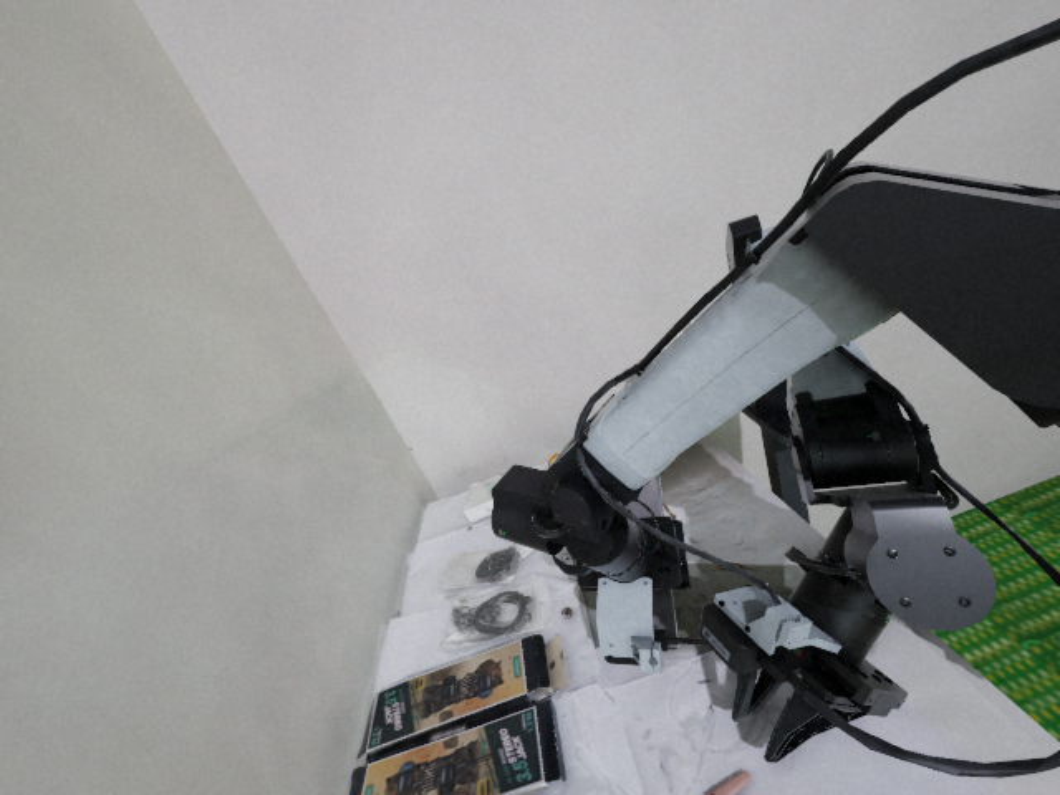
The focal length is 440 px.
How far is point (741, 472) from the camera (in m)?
0.68
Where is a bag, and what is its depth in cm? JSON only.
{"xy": [530, 602], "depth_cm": 58.1}
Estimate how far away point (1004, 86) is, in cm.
83.6
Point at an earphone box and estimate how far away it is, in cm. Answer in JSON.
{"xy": [398, 727], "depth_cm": 47.2}
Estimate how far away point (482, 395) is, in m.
0.97
